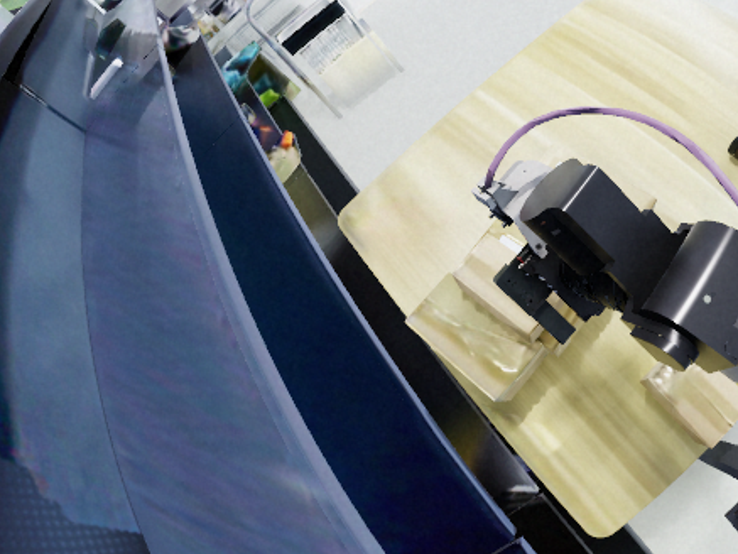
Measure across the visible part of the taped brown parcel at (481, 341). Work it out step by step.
Real span: about 19.3 cm
Opposite edges: (428, 295), (526, 380)
Span in the image = sqrt((526 - 428)^2 + (380 - 295)^2) = 130 px
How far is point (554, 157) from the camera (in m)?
0.640
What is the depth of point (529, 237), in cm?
35.3
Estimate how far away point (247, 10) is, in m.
1.478
